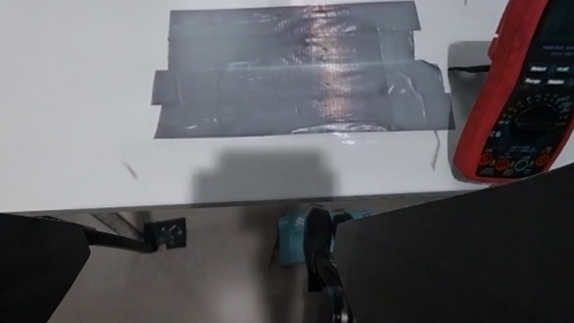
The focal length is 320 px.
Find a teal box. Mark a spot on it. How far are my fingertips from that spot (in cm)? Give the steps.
Where the fingertips would meet: at (209, 239), depth ≈ 9.4 cm
Teal box: at (293, 232), depth ≈ 103.0 cm
Forward = object depth - fingertip depth = 103.0 - 9.4 = 93.6 cm
Right of the fingertips ≈ 15.1 cm
Down from the fingertips ≈ 14.1 cm
Distance = √(forward² + right² + down²) = √(93.6² + 15.1² + 14.1²) = 95.9 cm
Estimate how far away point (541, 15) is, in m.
0.23
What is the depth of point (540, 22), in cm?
23.5
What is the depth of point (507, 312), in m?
0.03
